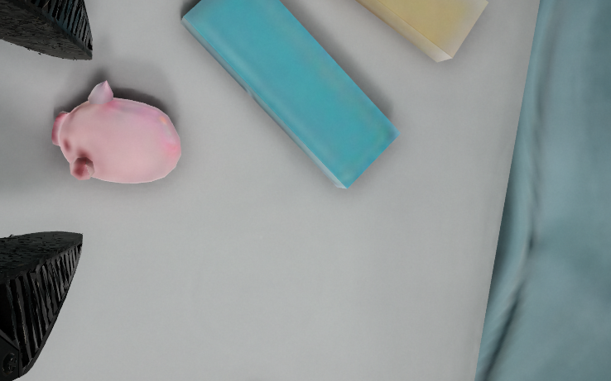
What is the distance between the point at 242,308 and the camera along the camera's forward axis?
0.888 feet

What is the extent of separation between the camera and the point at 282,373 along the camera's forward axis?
0.277m

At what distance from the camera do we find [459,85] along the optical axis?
0.292m

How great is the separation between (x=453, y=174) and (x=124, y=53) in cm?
14.9

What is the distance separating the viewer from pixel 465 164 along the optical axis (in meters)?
0.295

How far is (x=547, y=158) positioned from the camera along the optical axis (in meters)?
0.334

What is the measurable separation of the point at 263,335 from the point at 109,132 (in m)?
0.106

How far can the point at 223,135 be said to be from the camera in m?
0.264

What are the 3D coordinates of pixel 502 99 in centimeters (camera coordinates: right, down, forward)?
(8.9, -4.1, 29.8)

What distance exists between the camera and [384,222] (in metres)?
0.286

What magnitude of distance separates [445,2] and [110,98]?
5.51 inches

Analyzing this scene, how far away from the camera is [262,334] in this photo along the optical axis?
27.4 cm

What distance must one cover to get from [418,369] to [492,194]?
8.7 centimetres

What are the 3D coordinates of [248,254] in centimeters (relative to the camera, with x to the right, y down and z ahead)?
(-2.4, 2.6, 27.0)

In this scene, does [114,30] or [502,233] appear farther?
[502,233]

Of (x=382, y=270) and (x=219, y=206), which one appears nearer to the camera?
(x=219, y=206)

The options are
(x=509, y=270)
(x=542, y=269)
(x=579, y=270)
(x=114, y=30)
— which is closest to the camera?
(x=114, y=30)
